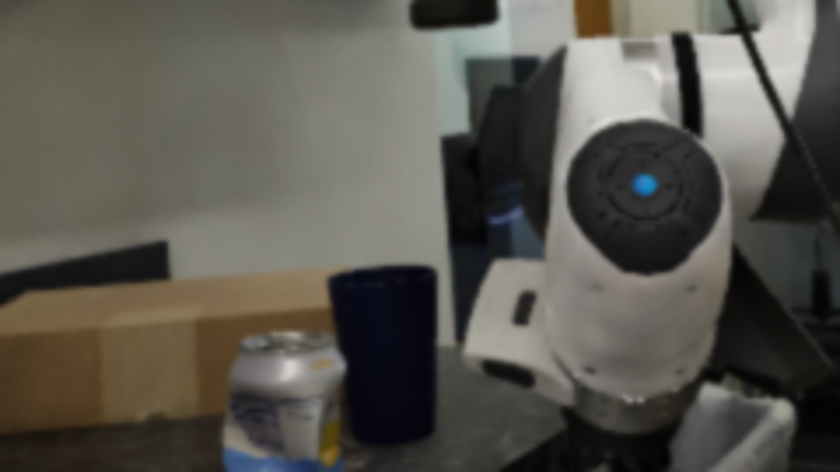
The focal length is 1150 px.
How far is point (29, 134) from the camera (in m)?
1.187
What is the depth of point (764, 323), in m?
0.641
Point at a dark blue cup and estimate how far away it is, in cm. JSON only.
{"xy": [397, 316], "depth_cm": 80.7}
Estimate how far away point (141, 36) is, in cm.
132.2
